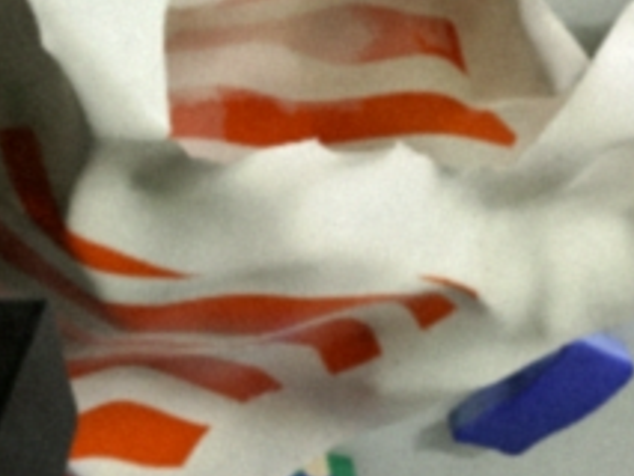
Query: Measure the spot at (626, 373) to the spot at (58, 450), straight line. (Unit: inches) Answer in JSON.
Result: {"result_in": 22.0}
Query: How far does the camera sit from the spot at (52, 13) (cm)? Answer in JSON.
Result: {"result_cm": 23.1}
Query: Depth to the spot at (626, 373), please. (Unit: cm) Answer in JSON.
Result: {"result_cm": 62.3}
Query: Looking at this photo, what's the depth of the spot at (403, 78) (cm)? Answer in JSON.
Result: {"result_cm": 44.6}
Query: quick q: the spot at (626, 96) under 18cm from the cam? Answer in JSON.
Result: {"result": false}
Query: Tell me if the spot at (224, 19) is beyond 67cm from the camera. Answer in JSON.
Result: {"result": false}
